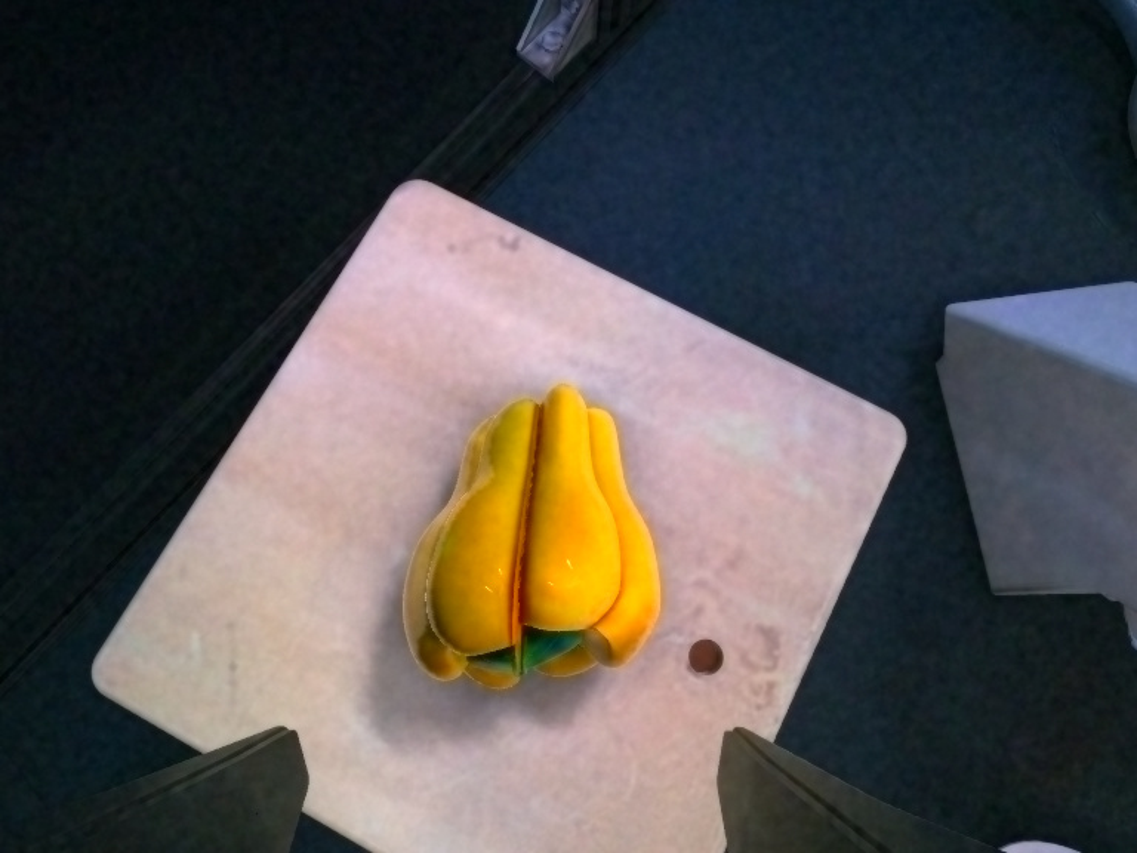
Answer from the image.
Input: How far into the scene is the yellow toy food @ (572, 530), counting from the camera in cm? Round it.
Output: approximately 15 centimetres
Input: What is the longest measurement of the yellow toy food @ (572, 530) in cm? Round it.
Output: approximately 6 centimetres
